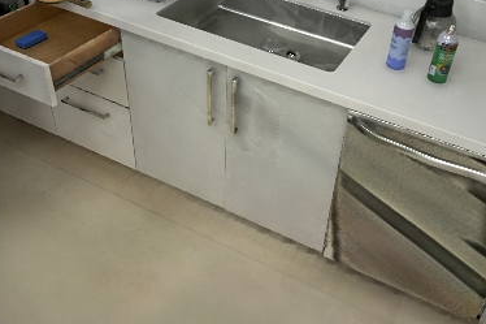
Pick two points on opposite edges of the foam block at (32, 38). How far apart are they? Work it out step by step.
True size ≈ 11.6 cm
Endpoints: (17, 46), (46, 32)
Size in pixels = √((46 − 17)² + (46 − 32)²) = 32 px
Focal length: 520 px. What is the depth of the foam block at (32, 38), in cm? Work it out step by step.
Depth = focal length × true size ÷ size in pixels = 520 × 11.6 ÷ 32 = 188.5 cm
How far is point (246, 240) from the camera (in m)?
2.169
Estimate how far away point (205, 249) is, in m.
2.113
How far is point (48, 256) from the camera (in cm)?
201.5
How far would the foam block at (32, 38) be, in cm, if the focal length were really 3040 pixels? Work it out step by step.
Depth = focal length × true size ÷ size in pixels = 3040 × 11.6 ÷ 32 = 1102.0 cm
